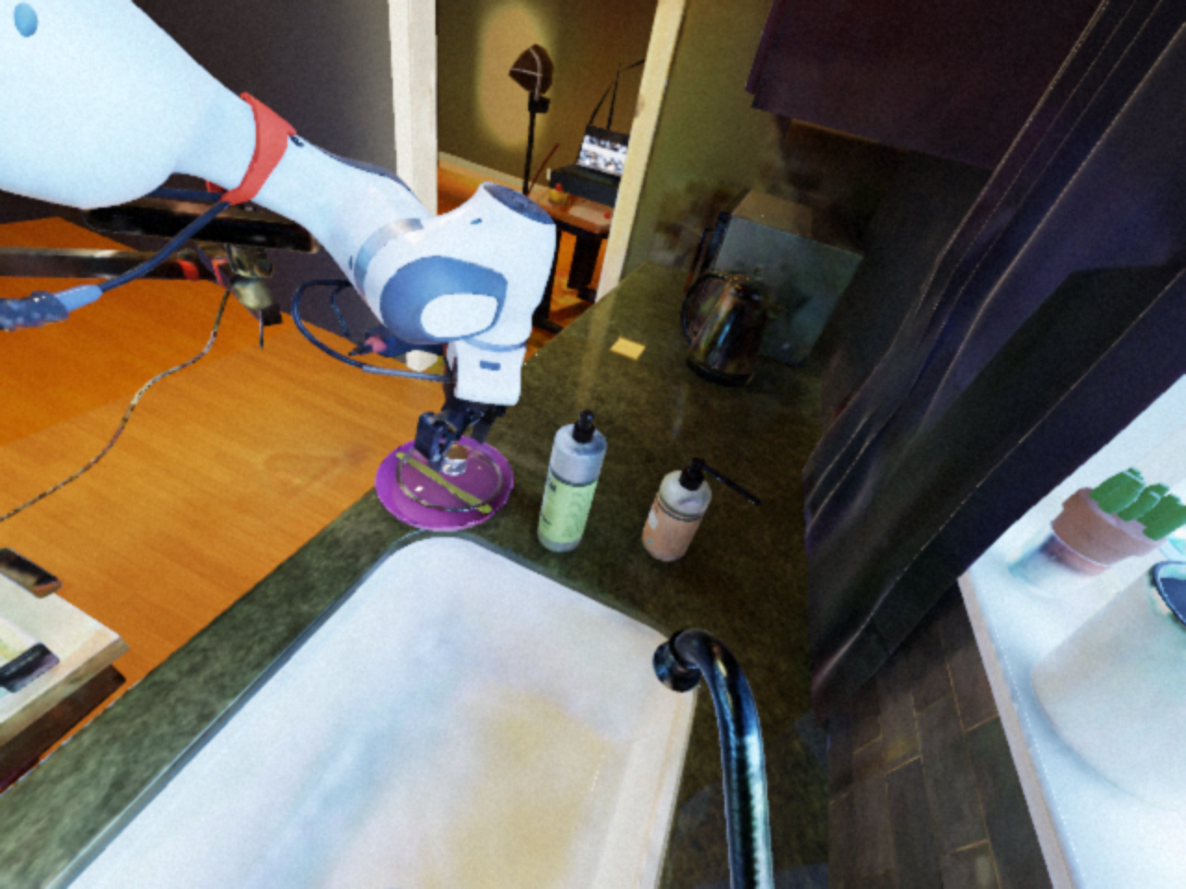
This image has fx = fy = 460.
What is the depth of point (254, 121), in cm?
31.8
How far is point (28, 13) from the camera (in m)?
0.171
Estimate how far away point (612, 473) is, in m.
0.766
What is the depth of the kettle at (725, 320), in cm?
109.1
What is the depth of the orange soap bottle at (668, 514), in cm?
59.1
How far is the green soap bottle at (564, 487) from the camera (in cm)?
57.0
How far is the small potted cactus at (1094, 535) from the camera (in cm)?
29.8
